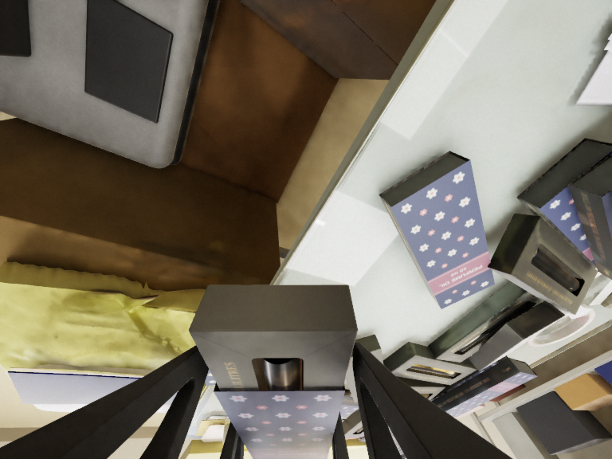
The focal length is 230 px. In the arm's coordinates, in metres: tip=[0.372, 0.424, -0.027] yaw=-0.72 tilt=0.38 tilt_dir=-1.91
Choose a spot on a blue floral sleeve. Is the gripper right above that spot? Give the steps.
Blue floral sleeve: at (269, 432)
Going straight down, the gripper lands at: (280, 340)
Error right in the image ≈ -0.012 m
Error up in the image ≈ -0.070 m
Image right, in the arm's axes = (cos(yaw), sin(yaw)) = (cos(-0.72), sin(-0.72)) = (0.752, -0.659)
Image up, in the arm's axes = (-sin(yaw), cos(yaw)) = (0.659, 0.752)
Move = error right × image right + error up × image up = -0.012 × (0.752, -0.659) + (-0.070) × (0.659, 0.752) = (-0.055, -0.045) m
Target = tip + move = (0.372, 0.424) + (-0.055, -0.045) = (0.317, 0.379) m
Length of the move = √((-0.055)² + (-0.045)²) = 0.071 m
Lined up (within 0.02 m)? 0.071 ≥ 0.02, so no
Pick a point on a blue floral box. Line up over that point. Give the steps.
Blue floral box: at (459, 247)
Going straight down, the gripper lands at: (280, 340)
Error right in the image ≈ 0.161 m
Error up in the image ≈ -0.015 m, after correcting for the viewing angle (in raw pixels, the point is above the landing spot)
Image right, in the arm's axes = (cos(yaw), sin(yaw)) = (cos(-0.72), sin(-0.72)) = (0.752, -0.659)
Image up, in the arm's axes = (-sin(yaw), cos(yaw)) = (0.659, 0.752)
Move = error right × image right + error up × image up = 0.161 × (0.752, -0.659) + (-0.015) × (0.659, 0.752) = (0.111, -0.117) m
Target = tip + move = (0.372, 0.424) + (0.111, -0.117) = (0.483, 0.307) m
Length of the move = √(0.111² + (-0.117)²) = 0.161 m
Lined up before the move (within 0.02 m)? 0.161 ≥ 0.02, so no
